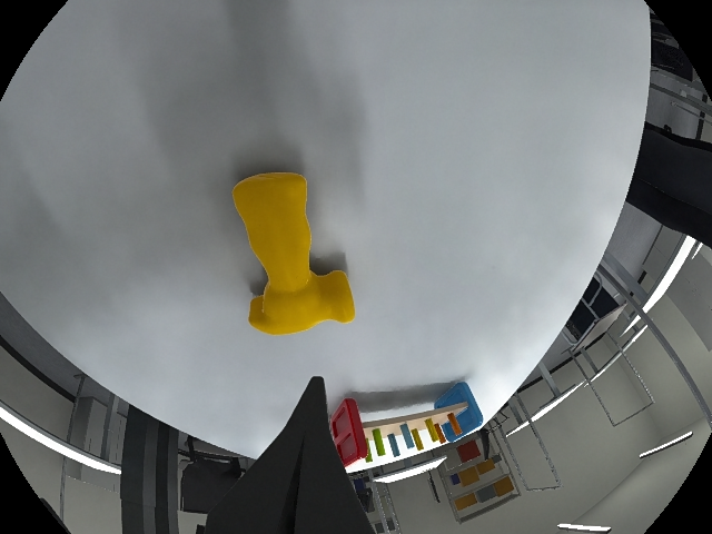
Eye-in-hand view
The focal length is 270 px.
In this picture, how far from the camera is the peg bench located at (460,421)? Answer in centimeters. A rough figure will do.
Estimated at 42 cm.
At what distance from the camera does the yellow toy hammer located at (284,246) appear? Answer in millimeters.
Its depth is about 145 mm.
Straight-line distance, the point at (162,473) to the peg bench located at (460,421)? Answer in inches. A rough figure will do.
~27 in
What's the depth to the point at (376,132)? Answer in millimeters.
It's roughly 143 mm from the lens.
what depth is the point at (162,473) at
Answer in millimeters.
400 mm, roughly.
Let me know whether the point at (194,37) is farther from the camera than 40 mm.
Yep.
